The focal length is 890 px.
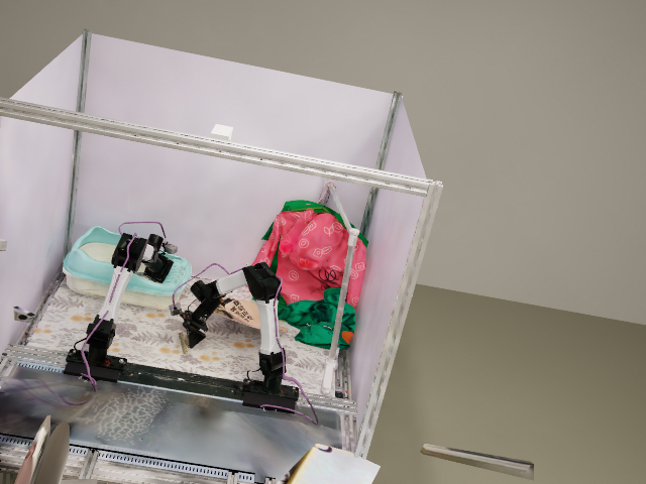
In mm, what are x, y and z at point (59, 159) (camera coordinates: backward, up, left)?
(-3339, 310, 995)

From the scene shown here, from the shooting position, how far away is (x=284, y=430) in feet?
9.710

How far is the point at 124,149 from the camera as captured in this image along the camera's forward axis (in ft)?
11.736

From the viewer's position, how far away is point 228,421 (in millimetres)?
2938

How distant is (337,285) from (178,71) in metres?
1.070

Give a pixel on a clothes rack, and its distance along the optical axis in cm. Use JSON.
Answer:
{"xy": [332, 358], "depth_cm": 333.7}

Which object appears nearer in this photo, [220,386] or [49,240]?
[220,386]

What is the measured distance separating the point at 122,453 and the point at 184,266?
1.026 metres

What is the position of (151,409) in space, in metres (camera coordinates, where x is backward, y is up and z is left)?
(-2.913, -0.552, 0.562)

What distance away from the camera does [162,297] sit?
3440mm

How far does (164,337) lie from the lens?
10.891ft

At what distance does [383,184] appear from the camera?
97.25 inches

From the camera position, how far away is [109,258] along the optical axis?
3.709 m

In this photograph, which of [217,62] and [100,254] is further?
[100,254]

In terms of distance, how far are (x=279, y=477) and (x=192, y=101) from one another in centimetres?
153.5

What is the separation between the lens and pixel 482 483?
13.619 feet

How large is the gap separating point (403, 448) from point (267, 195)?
4.813 feet
